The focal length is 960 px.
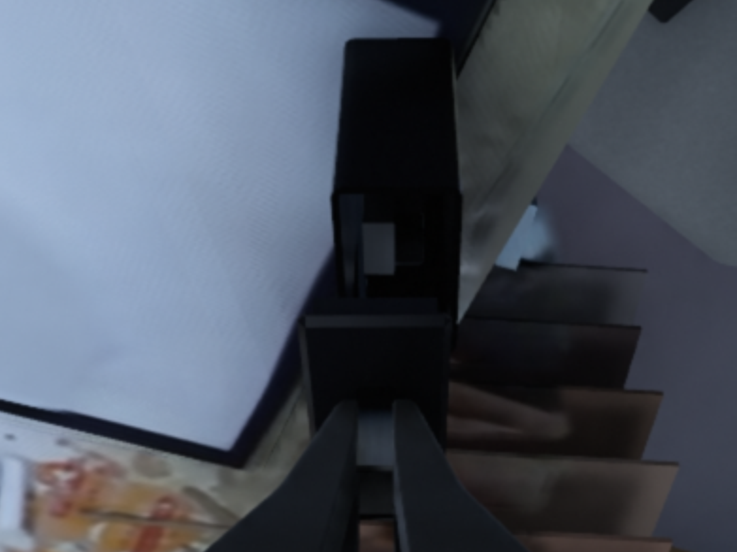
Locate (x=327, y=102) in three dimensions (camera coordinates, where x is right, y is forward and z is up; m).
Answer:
(-0.009, 0.214, 0.038)

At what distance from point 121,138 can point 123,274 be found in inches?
1.70

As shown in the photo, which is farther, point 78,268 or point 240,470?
point 240,470

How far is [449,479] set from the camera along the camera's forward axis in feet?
0.385

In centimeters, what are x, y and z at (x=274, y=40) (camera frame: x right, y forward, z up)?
(-2.0, 20.5, 4.9)

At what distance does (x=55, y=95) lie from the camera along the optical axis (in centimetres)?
21.6

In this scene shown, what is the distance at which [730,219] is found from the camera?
87.3 cm

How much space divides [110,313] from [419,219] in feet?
0.331

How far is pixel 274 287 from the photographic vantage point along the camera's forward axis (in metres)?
0.254

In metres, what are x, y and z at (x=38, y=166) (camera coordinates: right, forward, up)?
(-0.077, 0.229, 0.025)

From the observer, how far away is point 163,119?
21.9cm

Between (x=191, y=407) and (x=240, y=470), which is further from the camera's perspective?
(x=240, y=470)

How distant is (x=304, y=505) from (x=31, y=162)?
0.148 m

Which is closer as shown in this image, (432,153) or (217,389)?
(432,153)

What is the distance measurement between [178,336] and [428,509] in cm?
17.0

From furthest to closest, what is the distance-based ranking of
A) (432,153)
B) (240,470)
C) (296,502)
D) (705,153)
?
(705,153), (240,470), (432,153), (296,502)

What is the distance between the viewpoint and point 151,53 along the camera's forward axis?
0.682ft

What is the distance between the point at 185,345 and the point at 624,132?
24.47 inches

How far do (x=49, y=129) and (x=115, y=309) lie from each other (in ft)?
0.191

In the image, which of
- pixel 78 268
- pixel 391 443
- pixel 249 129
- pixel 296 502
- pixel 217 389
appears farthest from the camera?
pixel 217 389

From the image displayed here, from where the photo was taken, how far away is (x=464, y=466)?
3.398ft

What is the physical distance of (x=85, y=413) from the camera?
0.293 meters

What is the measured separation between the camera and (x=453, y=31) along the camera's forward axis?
20.1 centimetres
